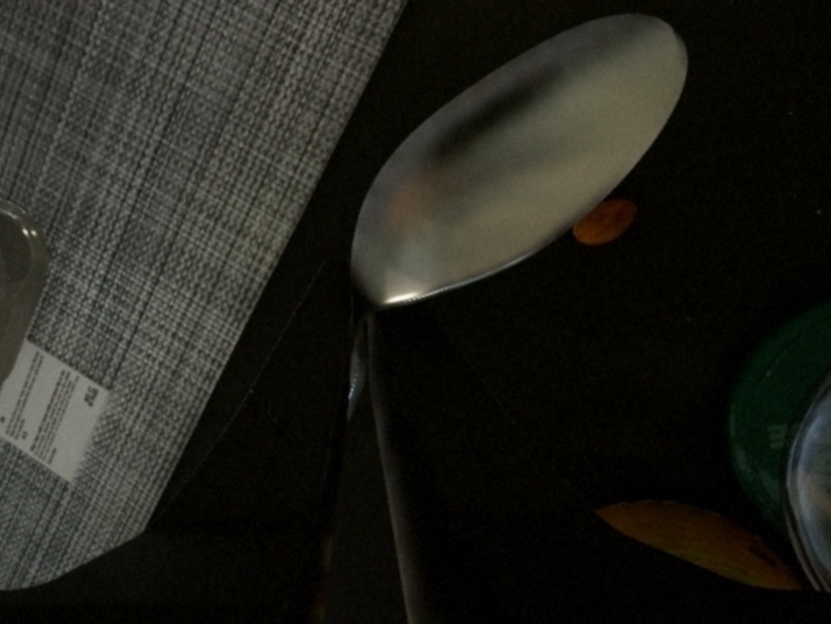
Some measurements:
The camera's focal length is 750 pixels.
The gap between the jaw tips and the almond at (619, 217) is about 124 millimetres.
